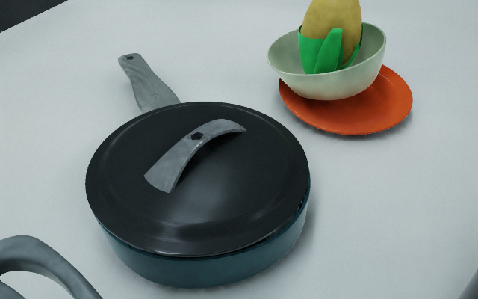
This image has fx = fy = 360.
Q: Does the cookware @ (160,156) measure less than 9 inches from side to side?
A: yes
Q: If I'm looking through this camera, how far away is the cookware @ (160,156)? Answer in a sentence.
A: The camera sees the cookware @ (160,156) at a depth of 7.2 inches.
